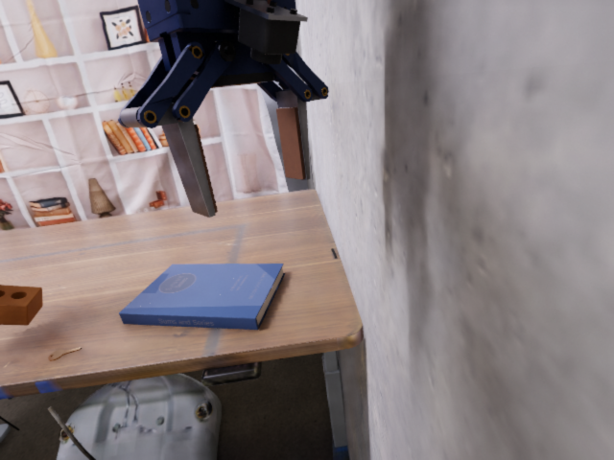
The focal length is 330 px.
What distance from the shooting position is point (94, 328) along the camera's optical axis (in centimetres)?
56.0

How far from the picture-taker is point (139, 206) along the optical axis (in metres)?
1.133

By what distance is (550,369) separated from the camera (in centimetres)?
10.8

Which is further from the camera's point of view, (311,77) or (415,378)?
(415,378)

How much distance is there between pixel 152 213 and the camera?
111.7 cm

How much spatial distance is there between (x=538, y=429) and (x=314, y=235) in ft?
2.241

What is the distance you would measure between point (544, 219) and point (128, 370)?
53.1cm

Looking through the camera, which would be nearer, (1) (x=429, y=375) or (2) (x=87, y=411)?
(1) (x=429, y=375)

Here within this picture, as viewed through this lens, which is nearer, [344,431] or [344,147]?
[344,147]

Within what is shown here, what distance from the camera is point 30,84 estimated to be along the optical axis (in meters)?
0.975

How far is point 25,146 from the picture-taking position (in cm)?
103.0

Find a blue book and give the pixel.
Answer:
(253, 284)

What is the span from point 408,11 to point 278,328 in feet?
1.410

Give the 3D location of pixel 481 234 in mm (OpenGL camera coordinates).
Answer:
(74, -2, -140)

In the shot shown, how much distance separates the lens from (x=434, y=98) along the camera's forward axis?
0.169m

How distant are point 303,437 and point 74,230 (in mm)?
1082

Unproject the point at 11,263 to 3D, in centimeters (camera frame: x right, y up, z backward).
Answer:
(-77.7, -8.7, -86.6)

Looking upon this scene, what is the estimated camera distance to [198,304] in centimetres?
54.4
